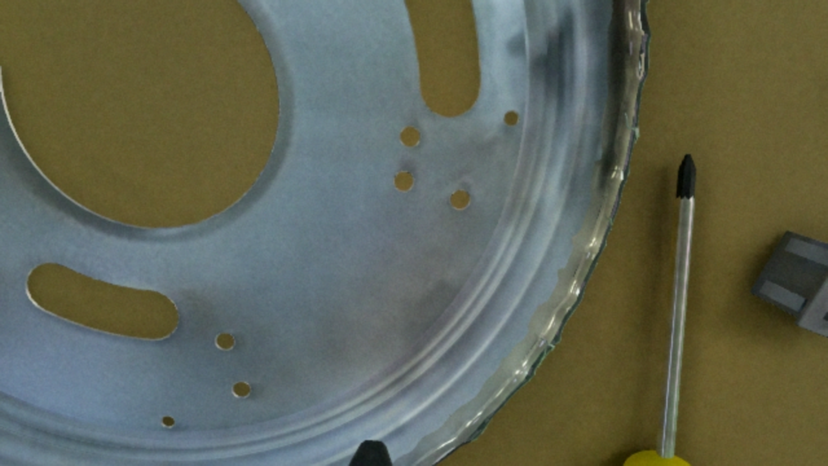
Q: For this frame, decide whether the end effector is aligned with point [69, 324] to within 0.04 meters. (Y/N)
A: N
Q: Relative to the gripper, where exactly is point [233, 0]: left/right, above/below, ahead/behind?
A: 0.037 meters to the left; 0.092 meters up; 0.063 meters forward
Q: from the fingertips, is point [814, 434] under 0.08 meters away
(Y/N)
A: N
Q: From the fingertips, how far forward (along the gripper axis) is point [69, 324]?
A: 0.051 meters
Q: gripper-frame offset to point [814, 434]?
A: 0.146 meters to the right; 0.042 meters down; 0.050 meters forward
